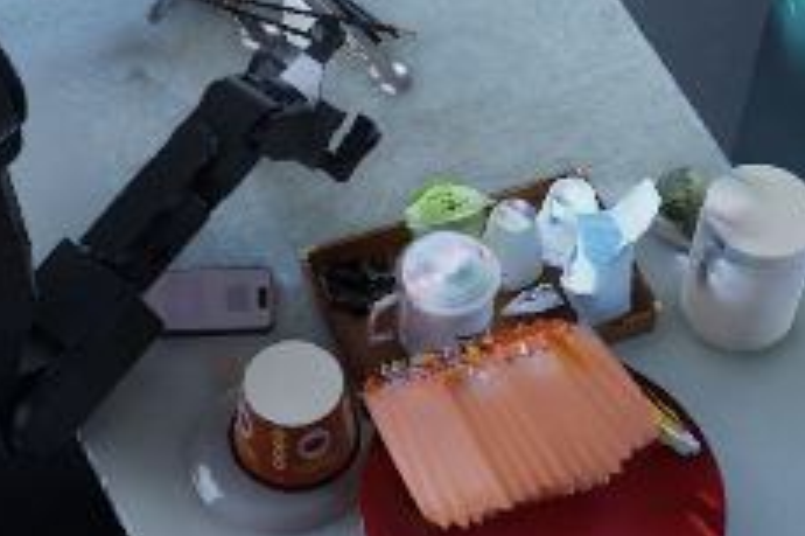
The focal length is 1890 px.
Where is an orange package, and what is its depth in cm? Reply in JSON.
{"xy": [547, 411], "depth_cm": 153.6}
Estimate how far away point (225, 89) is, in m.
1.722
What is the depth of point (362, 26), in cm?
200.0
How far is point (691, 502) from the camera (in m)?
1.593
